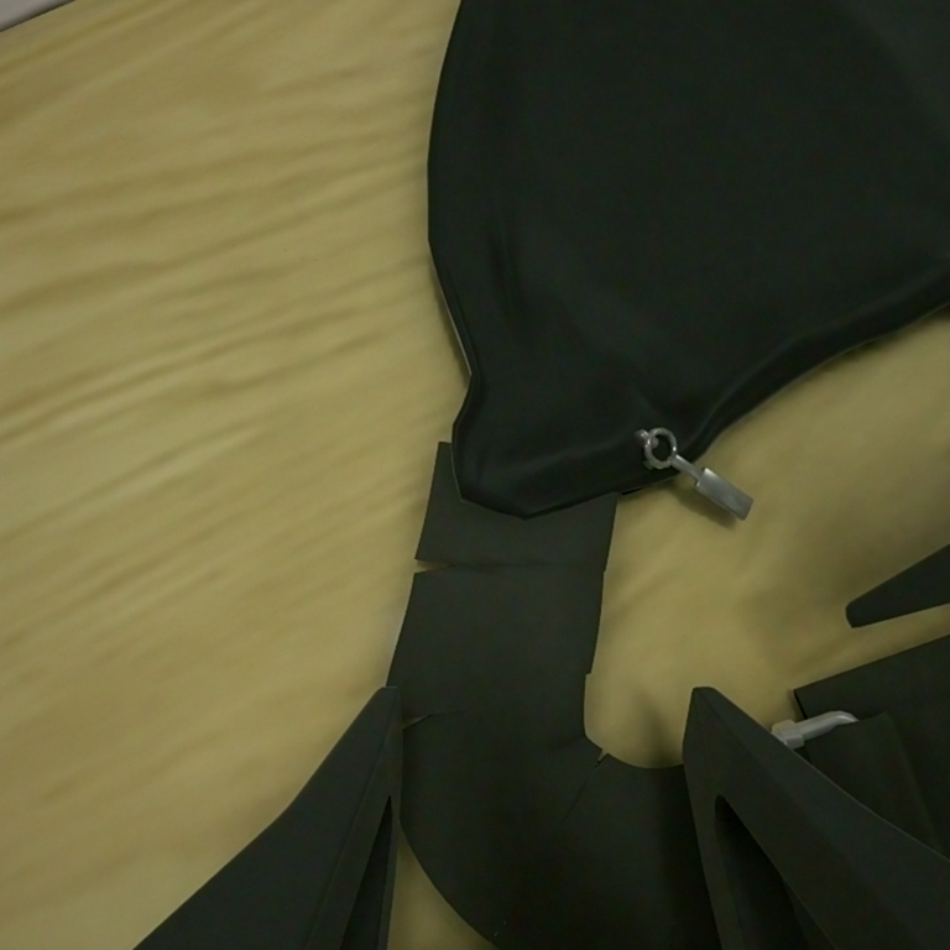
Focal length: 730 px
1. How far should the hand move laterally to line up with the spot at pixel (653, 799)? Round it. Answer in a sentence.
Seen from the wrist camera, the spot at pixel (653, 799) is offset from the fingertips by 0.02 metres right.
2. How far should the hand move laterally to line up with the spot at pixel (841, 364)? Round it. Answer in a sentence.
Seen from the wrist camera, the spot at pixel (841, 364) is offset from the fingertips by 0.07 metres right.
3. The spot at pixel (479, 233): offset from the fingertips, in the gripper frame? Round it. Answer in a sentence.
The TCP reaches the spot at pixel (479, 233) after a tool-frame translation of 0.01 metres left, 0.06 metres up and 0.09 metres forward.
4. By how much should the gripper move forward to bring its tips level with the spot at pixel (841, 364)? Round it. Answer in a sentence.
Counting only the direction the gripper points, the spot at pixel (841, 364) is ahead of the jaw tips by 0.08 metres.
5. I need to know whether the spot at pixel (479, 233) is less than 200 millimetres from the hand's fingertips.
Yes.
